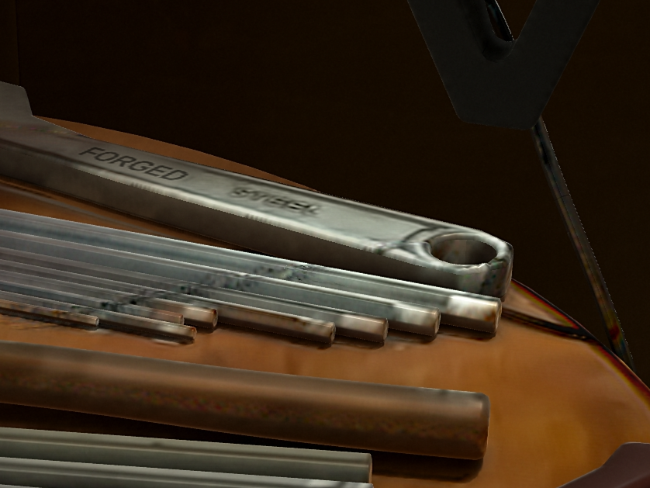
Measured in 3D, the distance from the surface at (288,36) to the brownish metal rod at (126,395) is 618 mm.
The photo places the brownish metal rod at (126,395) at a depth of 405 mm.
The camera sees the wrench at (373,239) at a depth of 481 mm.
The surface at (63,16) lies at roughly 1014 mm from the camera.
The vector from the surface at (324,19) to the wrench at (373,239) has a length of 532 mm.
